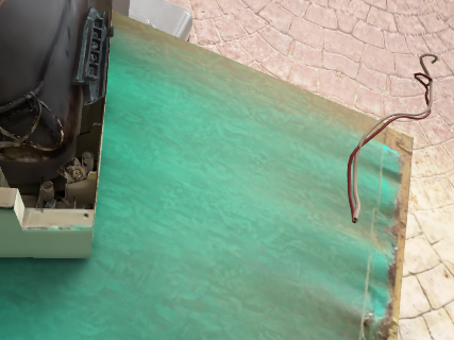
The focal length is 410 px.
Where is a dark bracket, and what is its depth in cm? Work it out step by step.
Pixel: (90, 73)
Opposite edges: (75, 55), (107, 57)
Size in the image = √((107 − 75)² + (57 − 55)²) = 32 px
Real size ≈ 3.8 cm
Depth = focal length × real size / size in the image = 410 × 3.8 / 32 = 48.7 cm
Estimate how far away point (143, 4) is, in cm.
131.7
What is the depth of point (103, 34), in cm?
52.3
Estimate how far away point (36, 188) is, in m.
0.50
